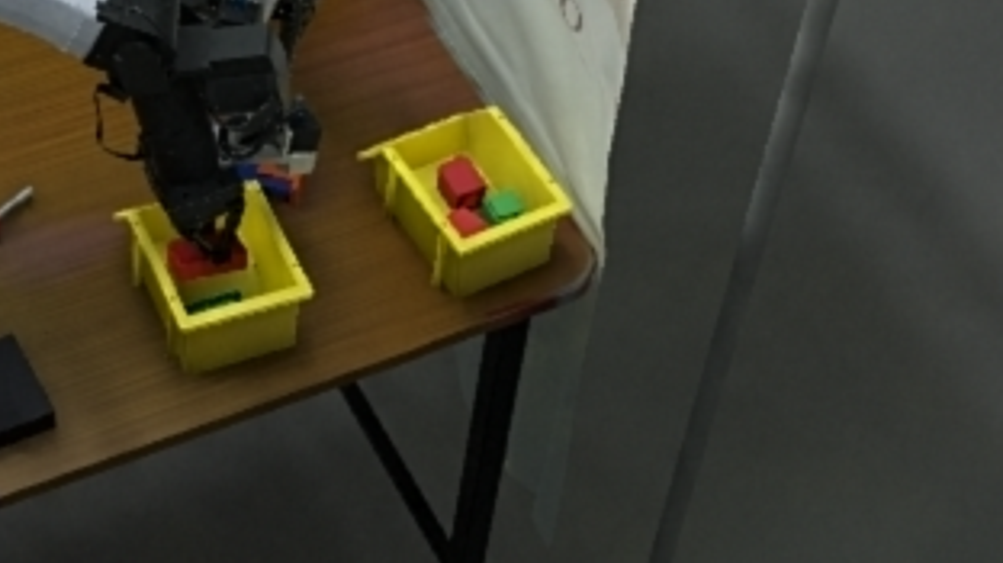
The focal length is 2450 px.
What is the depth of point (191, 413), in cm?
205.6
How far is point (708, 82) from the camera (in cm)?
342.1
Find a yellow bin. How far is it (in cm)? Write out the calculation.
Location: (400, 172)
Edge pixels: (434, 122), (511, 276)
Span in the image = sqrt((511 - 434)^2 + (276 - 122)^2) = 172 px
Actual span ≈ 16.5 cm
Depth = focal length * actual span / span in the image = 2450 * 16.5 / 172 = 235.0 cm
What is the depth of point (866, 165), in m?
3.353
